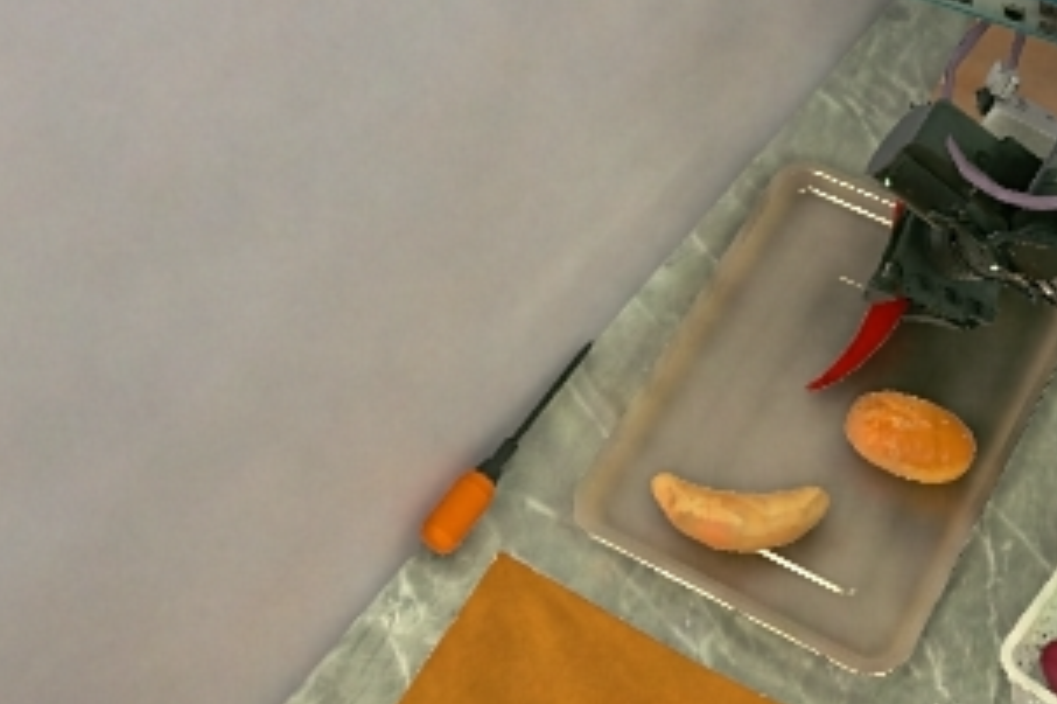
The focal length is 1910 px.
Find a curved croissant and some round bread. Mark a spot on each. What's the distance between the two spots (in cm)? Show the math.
Curved croissant: pixel (743, 530), depth ≈ 124.8 cm
Round bread: pixel (922, 429), depth ≈ 127.2 cm
Gap across the image ≈ 13.6 cm
Depth gap = 127.2 − 124.8 = 2.4 cm
Distance = √(gap across the image² + depth gap²) = √(13.6² + 2.4²) = 13.8 cm
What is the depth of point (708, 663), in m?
1.235
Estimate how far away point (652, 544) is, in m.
1.282
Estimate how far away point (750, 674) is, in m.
1.229
